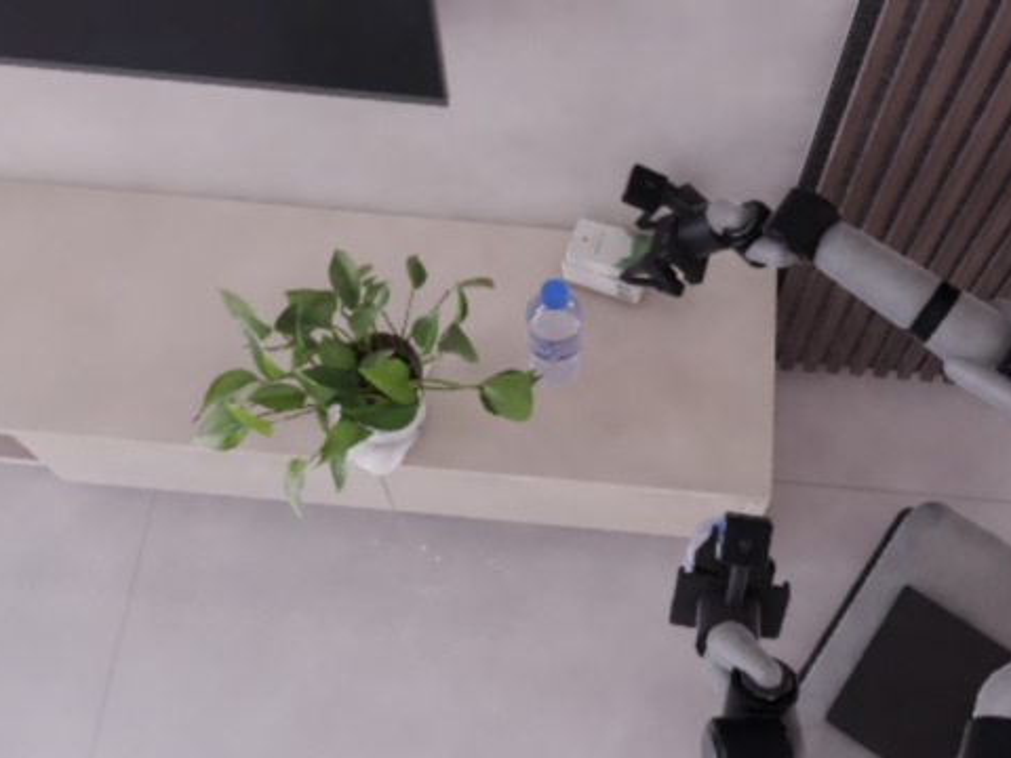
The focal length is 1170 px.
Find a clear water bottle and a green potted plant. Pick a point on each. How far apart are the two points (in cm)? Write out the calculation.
Clear water bottle: pixel (550, 352), depth ≈ 131.4 cm
Green potted plant: pixel (386, 373), depth ≈ 115.1 cm
Difference across the image ≈ 15.9 cm
Depth difference = 131.4 - 115.1 = 16.3 cm
Total distance = sqrt(difference across the image^2 + depth difference^2) = sqrt(15.9^2 + 16.3^2) = 22.8 cm
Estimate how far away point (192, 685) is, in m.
1.549
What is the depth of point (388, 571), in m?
1.617
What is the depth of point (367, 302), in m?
1.272
